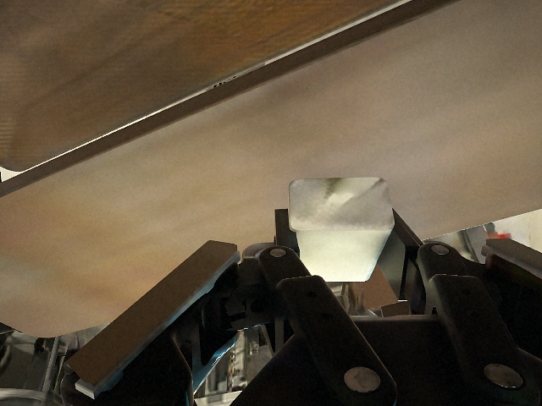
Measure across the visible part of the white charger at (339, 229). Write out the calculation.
True size: about 3.7 cm
Edge pixels: (289, 229), (392, 229)
Size in pixels = 392 - 289 = 103 px
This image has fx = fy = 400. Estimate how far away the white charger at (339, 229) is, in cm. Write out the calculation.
Distance = focal length * true size / size in pixels = 400 * 3.7 / 103 = 14.4 cm
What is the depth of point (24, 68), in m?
0.31
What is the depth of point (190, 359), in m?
0.10
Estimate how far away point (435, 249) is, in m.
0.13
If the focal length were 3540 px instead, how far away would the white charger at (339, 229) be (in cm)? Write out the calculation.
Distance = focal length * true size / size in pixels = 3540 * 3.7 / 103 = 127.2 cm
